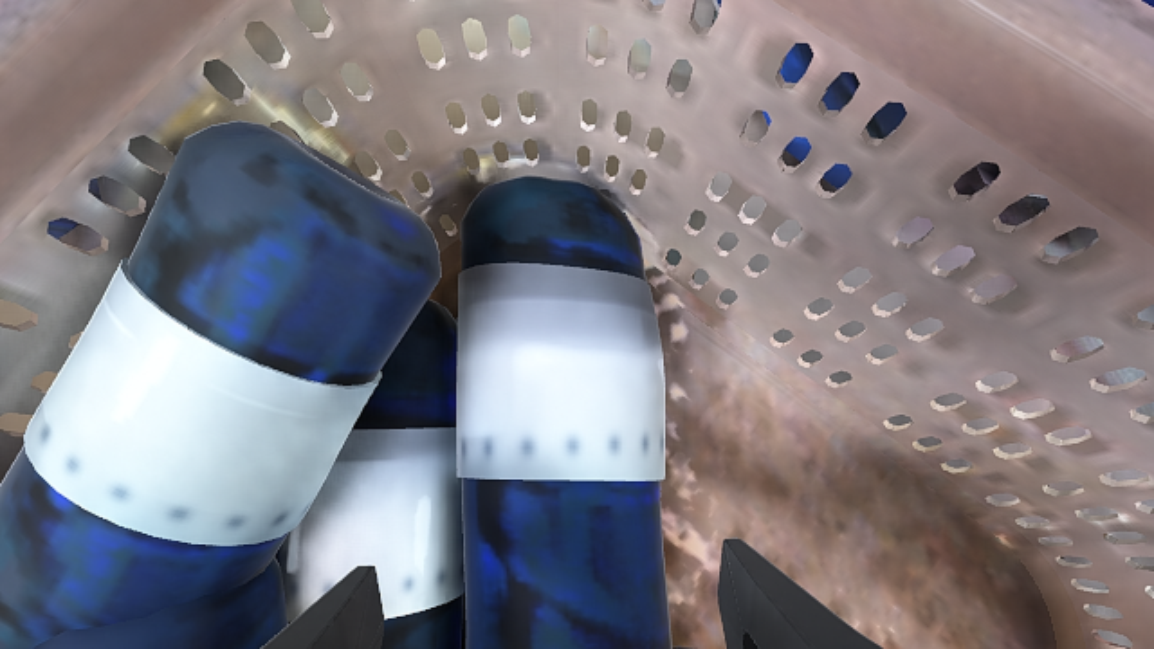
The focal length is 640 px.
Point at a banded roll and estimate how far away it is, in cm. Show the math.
Location: (563, 410)
Edges: (456, 415), (665, 410)
Span in pixels = sqrt((665 - 456)**2 + (415 - 410)**2) = 209 px
Actual span ~ 4.7 cm
Distance = focal length * actual span / span in pixels = 640 * 4.7 / 209 = 14.4 cm
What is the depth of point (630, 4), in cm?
11.7
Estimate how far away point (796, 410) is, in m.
0.179
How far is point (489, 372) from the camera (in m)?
0.138
